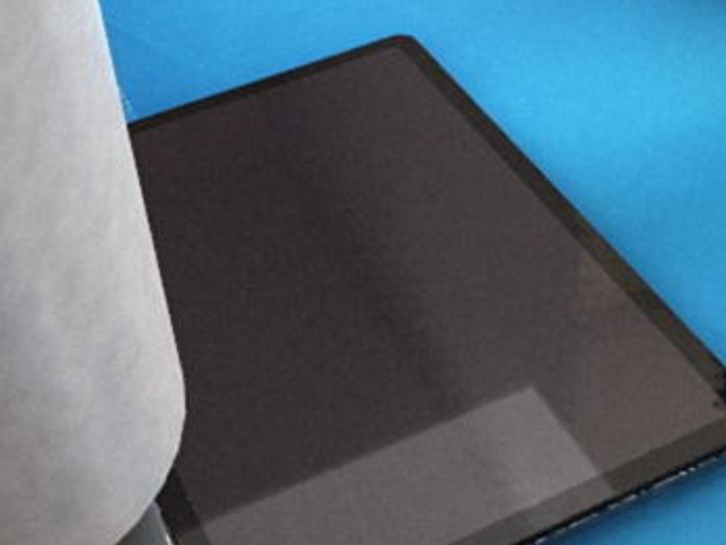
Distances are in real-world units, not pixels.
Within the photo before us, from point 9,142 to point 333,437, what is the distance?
0.210m

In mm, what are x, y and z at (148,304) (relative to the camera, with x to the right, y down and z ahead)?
(-36, 5, 205)

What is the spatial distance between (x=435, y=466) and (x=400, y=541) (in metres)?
0.026

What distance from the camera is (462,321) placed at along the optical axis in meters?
0.379

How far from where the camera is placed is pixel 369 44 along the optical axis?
49.0 centimetres

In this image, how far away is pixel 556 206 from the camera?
0.414 m

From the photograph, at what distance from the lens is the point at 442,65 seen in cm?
49.6

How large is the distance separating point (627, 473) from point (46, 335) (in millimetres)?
203

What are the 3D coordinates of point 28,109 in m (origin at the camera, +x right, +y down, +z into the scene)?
(-0.042, -0.020, 0.154)

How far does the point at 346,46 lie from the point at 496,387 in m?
0.203

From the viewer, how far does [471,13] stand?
0.521m

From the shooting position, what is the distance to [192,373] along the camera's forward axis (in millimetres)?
371

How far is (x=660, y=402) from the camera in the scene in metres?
0.351

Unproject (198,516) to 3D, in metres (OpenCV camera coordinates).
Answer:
(-0.045, 0.067, 0.333)

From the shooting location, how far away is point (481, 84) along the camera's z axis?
0.485 meters

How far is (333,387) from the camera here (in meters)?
0.363
